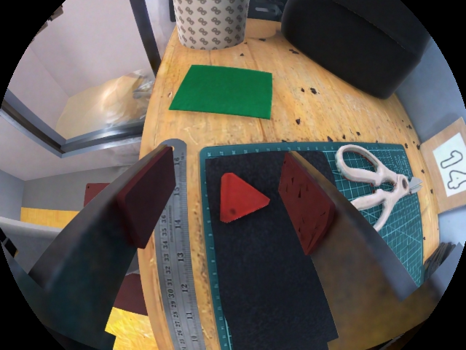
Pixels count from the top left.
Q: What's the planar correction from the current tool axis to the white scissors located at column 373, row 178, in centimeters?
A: 14.7 to the right, then 2.7 down
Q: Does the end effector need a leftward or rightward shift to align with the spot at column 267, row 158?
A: right
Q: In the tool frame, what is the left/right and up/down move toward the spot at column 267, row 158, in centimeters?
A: 3.2 to the right, then 1.5 down
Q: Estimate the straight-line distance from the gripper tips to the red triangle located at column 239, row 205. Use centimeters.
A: 4.4
